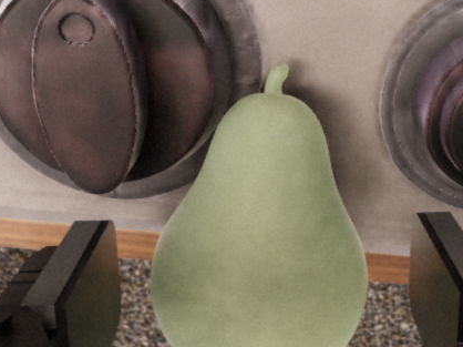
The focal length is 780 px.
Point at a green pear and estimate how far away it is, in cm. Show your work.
Location: (237, 300)
Edge pixels: (150, 270), (343, 204)
Size in the image = √((343 - 150)² + (270 - 204)²) = 204 px
Physical size ≈ 3.8 cm
Distance = focal length × physical size / size in the image = 780 × 3.8 / 204 = 14.5 cm
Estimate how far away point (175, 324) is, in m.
0.14
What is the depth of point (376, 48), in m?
0.16
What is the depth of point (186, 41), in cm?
14.4
